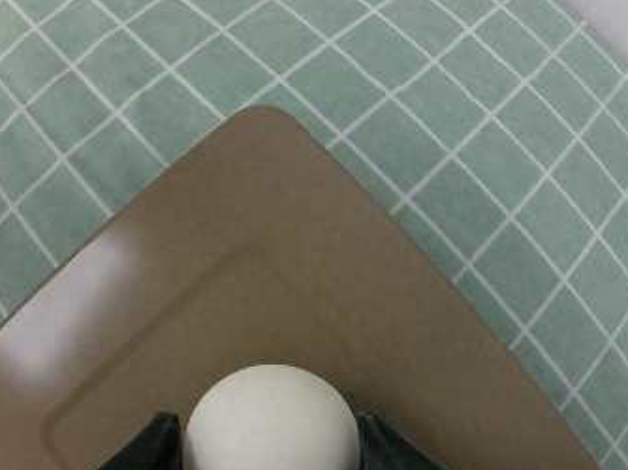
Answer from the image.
Input: Estimate how far from the lens the point at column 155, row 313 is. Answer in cm.
Output: 14.2 cm.
Input: Compute the depth difference, the point at column 414, row 119 minus the point at column 147, row 378. Answer in cm.
Output: 13.0 cm.
Input: The point at column 602, row 313 further away than the point at column 243, row 192? Write 1 for yes and 0 for no.
Output: 1
Input: Would you say the point at column 371, row 64 is behind the point at column 333, row 427, depth-wise, from the camera's view? Write 1 for yes and 0 for no.
Output: 1
